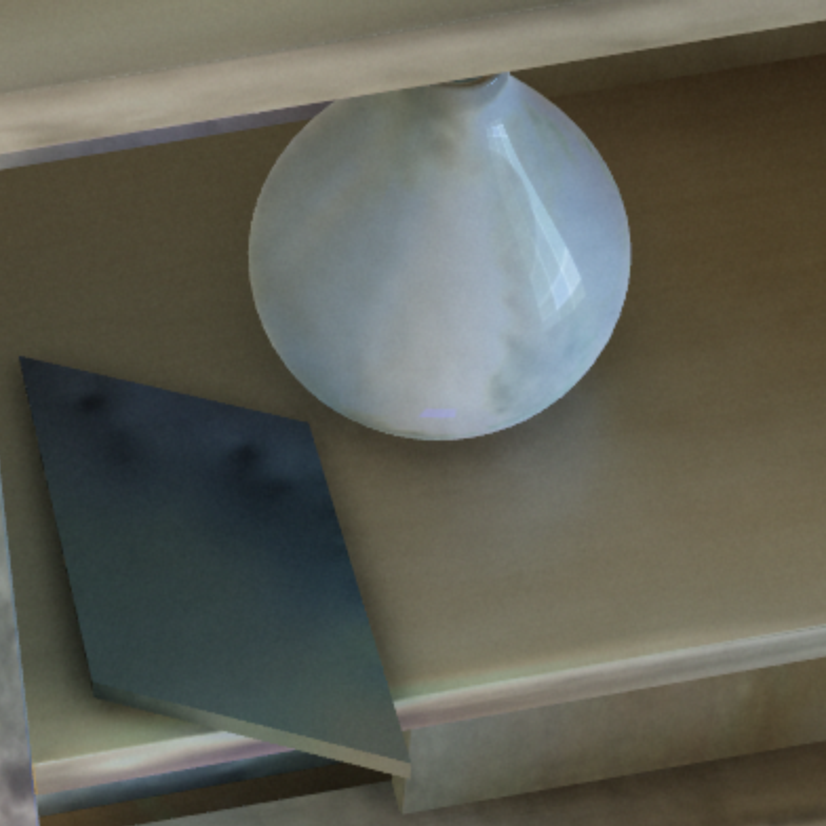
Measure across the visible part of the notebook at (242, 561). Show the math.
True span ≈ 8.4 cm
Edge pixels: (72, 599), (343, 539)
Span in pixels = √((343 − 72)² + (599 − 539)²) = 278 px
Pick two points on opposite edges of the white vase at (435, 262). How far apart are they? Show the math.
True span ≈ 11.0 cm
Edge pixels: (253, 293), (627, 231)
Span in pixels = √((627 − 253)² + (293 − 231)²) = 379 px
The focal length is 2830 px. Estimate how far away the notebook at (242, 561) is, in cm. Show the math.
Depth = focal length × true span ÷ span in pixels = 2830 × 8.4 ÷ 278 = 85.5 cm
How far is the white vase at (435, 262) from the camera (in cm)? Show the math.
Depth = focal length × true span ÷ span in pixels = 2830 × 11.0 ÷ 379 = 82.1 cm
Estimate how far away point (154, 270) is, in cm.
91.6
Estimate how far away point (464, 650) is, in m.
0.830
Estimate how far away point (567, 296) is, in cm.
81.2
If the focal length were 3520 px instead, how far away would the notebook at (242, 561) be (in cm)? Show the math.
Depth = focal length × true span ÷ span in pixels = 3520 × 8.4 ÷ 278 = 106.4 cm
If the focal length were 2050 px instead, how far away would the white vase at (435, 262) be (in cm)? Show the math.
Depth = focal length × true span ÷ span in pixels = 2050 × 11.0 ÷ 379 = 59.5 cm
